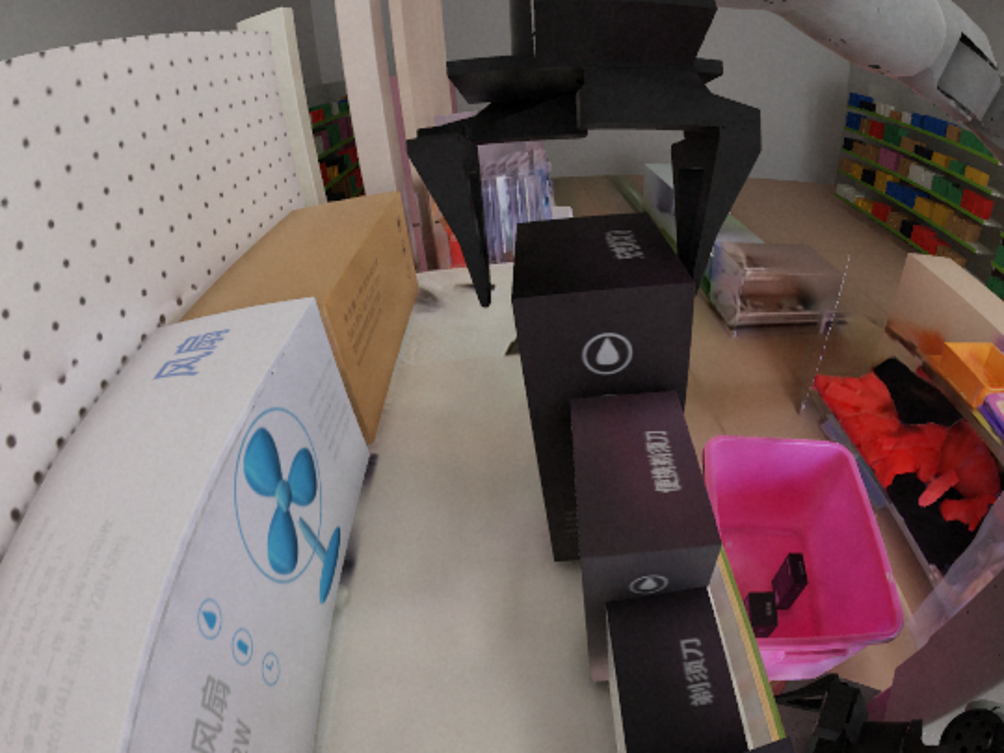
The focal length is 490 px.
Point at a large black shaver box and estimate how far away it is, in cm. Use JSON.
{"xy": [575, 341], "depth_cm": 17.8}
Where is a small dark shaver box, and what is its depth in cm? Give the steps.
Pixel: (627, 484)
Endpoints: (578, 540), (717, 529)
Apparent size = √((717 - 578)² + (540 - 529)²) = 139 px
Real size ≈ 4.2 cm
Distance from the camera = focal length × real size / apparent size = 490 × 4.2 / 139 = 14.8 cm
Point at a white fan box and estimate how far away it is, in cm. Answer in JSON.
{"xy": [80, 636], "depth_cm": 9.8}
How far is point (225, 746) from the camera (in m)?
0.12
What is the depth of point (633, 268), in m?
0.18
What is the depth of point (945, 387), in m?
1.26
